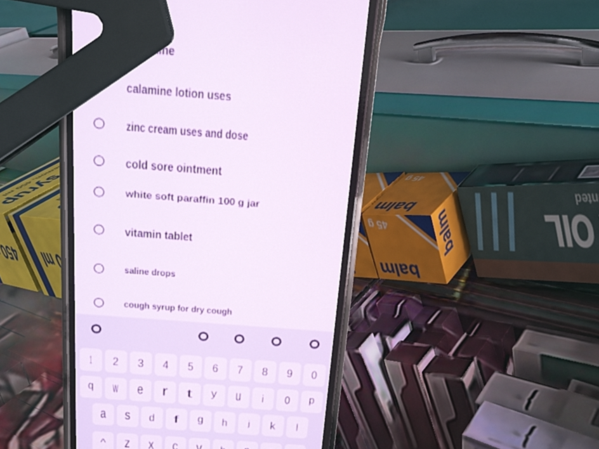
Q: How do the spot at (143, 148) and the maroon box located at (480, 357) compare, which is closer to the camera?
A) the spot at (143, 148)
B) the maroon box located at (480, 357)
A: A)
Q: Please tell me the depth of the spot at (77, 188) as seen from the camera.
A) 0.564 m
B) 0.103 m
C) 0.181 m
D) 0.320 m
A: C)
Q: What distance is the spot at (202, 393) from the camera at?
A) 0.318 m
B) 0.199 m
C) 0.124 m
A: B)
